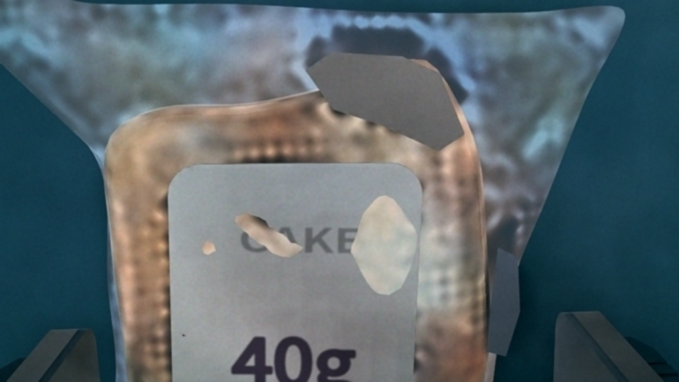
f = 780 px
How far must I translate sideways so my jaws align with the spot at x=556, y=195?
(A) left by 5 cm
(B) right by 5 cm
B
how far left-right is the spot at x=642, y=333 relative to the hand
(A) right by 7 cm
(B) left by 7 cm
A
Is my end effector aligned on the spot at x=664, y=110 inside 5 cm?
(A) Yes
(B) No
B
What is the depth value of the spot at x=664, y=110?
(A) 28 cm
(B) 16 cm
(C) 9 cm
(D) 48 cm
B
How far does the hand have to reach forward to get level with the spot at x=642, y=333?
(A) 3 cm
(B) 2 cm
B
